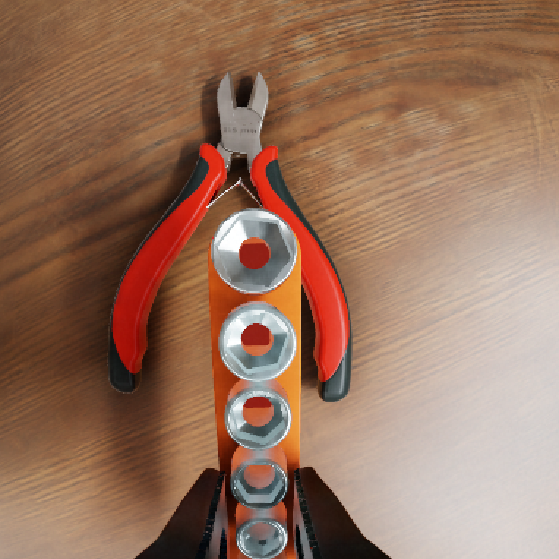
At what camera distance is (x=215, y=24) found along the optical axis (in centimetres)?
14.3

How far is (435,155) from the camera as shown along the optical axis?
0.15m

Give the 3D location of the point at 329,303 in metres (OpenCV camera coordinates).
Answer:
(0.015, 0.007, 0.135)

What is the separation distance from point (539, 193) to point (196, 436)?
6.21 inches

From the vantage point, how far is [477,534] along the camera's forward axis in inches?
6.15

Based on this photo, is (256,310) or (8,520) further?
(8,520)

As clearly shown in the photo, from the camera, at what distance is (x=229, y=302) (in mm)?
89

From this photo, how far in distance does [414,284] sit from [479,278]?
26 mm

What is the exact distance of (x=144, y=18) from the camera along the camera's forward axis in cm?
14.1

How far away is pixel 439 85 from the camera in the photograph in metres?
0.15

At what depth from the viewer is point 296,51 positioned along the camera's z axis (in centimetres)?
14.5

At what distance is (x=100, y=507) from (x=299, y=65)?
17.7cm

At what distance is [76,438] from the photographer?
14.4 centimetres

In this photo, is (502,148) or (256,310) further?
(502,148)

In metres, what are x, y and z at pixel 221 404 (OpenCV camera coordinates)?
(-0.012, 0.025, 0.088)

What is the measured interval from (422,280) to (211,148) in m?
0.08

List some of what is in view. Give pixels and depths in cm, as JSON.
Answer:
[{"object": "steel socket", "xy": [275, 363], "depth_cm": 8.3}]

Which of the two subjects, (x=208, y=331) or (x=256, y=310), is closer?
(x=256, y=310)
